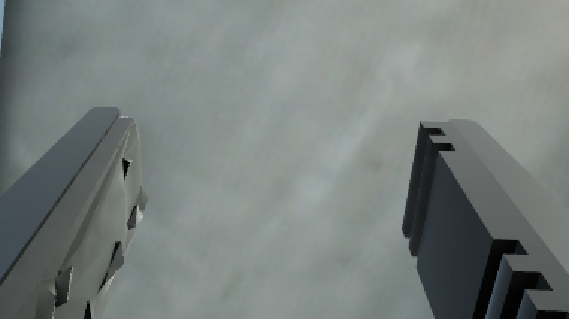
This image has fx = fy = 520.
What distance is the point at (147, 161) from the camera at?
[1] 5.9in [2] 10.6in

1

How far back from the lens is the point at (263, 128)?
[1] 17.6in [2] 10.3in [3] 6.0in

3

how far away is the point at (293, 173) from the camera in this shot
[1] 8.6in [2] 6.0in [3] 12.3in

2

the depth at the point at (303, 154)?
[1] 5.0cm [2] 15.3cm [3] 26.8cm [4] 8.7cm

2

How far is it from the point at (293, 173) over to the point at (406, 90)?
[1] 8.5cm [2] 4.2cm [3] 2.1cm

2

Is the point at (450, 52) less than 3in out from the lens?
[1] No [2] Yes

1

